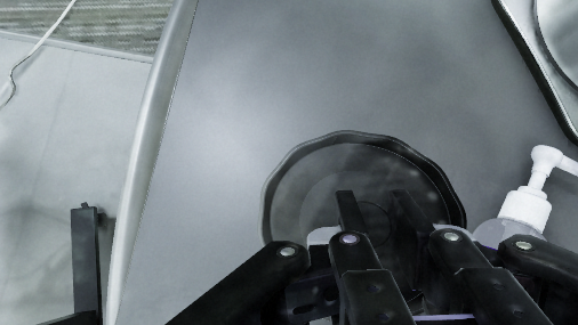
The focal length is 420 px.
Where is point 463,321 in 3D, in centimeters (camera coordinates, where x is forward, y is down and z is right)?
(9.1, 3.5, 3.8)

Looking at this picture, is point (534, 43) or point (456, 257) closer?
point (456, 257)

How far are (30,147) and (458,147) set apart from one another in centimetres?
124.4

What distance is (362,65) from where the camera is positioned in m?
0.318

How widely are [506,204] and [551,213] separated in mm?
51

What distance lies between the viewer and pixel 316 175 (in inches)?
7.03

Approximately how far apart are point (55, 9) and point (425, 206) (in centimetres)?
143.7

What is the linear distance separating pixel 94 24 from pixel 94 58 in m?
0.111

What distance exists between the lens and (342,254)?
11.2 centimetres

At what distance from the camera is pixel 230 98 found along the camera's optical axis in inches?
12.34

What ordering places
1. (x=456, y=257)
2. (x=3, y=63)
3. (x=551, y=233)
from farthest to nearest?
(x=3, y=63)
(x=551, y=233)
(x=456, y=257)

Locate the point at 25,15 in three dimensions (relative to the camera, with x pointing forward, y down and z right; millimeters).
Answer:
(1289, -445, -795)

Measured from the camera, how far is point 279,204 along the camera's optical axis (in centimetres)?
17.6

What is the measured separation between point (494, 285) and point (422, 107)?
23.6 cm

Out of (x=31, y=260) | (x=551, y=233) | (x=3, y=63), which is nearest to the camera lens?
(x=551, y=233)

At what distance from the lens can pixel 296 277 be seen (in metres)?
0.109

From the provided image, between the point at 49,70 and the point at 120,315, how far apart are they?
1195 millimetres

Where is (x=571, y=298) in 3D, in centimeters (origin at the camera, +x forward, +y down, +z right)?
(11.0, 3.6, 7.6)

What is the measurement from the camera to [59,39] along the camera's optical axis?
1267 mm

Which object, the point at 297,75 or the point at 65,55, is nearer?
the point at 297,75

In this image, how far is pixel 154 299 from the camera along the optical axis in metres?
0.285

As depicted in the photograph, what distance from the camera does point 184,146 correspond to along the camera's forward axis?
306mm

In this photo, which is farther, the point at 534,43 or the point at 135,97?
the point at 135,97
